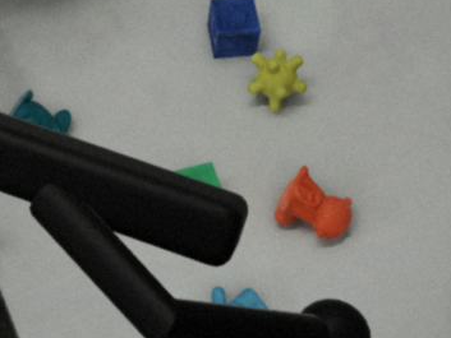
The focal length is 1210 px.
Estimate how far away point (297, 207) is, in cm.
135.1
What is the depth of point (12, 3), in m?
1.529
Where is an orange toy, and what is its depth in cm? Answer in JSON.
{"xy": [313, 200], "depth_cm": 136.4}
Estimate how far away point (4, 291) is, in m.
1.310
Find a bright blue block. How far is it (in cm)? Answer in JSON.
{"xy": [226, 18], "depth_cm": 148.1}
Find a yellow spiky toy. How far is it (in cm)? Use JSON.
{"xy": [274, 74], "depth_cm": 143.6}
